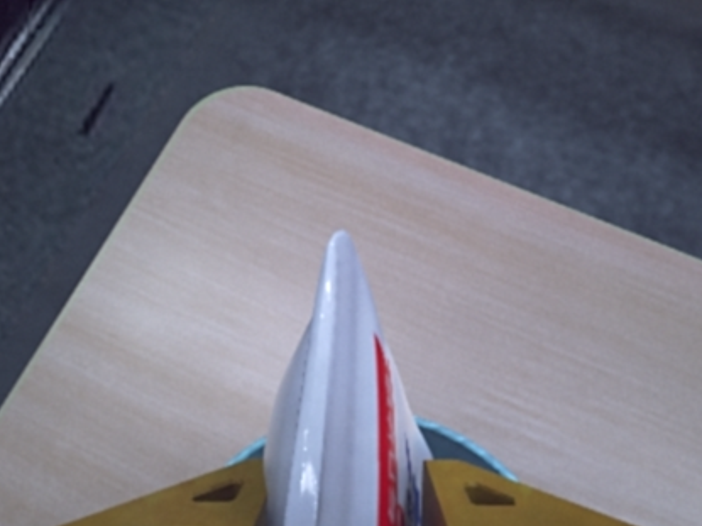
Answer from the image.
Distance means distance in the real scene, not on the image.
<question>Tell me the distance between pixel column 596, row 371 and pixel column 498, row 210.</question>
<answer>About 7.3 cm apart.</answer>
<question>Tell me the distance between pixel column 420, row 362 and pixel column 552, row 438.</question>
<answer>About 5.4 cm apart.</answer>
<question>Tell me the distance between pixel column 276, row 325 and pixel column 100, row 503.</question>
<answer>About 9.0 cm apart.</answer>
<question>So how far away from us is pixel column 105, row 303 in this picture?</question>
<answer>About 27.0 cm.</answer>
